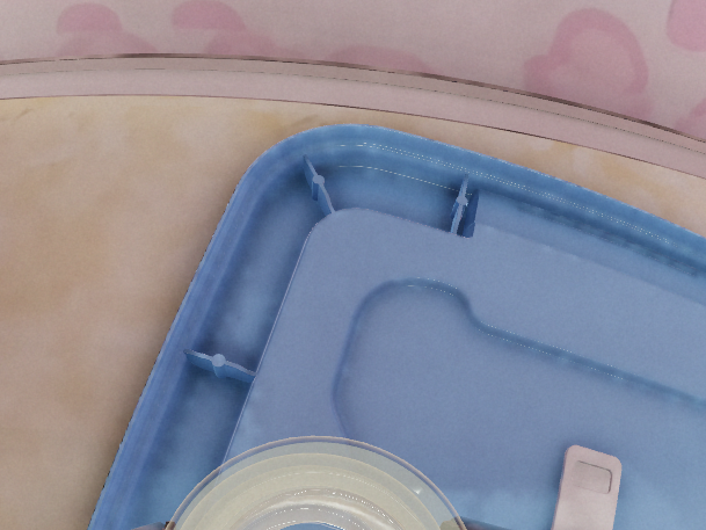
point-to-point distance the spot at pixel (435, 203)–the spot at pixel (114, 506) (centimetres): 14
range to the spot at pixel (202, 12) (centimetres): 23
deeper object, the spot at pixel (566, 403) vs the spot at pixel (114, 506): spot at pixel (566, 403)
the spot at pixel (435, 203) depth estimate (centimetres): 20
